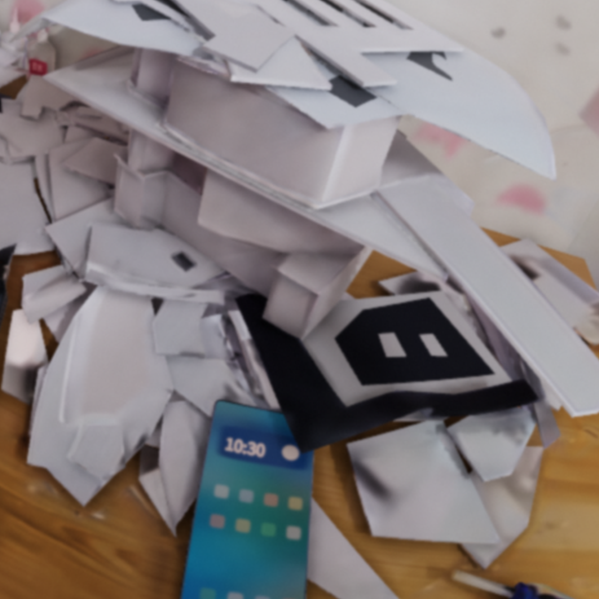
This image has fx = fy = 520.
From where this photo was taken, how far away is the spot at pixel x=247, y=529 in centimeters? roughly 33.0 cm
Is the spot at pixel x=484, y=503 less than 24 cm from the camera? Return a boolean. false
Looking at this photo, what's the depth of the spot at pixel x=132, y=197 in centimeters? roughly 44.8 cm
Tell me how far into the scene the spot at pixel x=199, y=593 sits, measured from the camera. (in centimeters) roughly 29.5 cm
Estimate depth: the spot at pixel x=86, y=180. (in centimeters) roughly 51.7 cm
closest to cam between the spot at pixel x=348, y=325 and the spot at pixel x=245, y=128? the spot at pixel x=245, y=128
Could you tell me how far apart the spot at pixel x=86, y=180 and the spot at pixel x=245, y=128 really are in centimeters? roughly 28.1 cm
